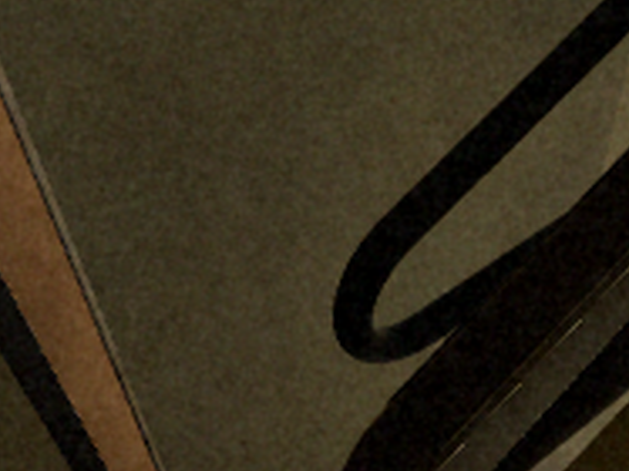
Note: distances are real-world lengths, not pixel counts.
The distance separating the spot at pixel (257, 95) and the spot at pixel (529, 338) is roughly 45.4 cm.
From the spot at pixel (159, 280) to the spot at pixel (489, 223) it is 29.2 cm.
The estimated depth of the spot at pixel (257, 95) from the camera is 56.7 cm.
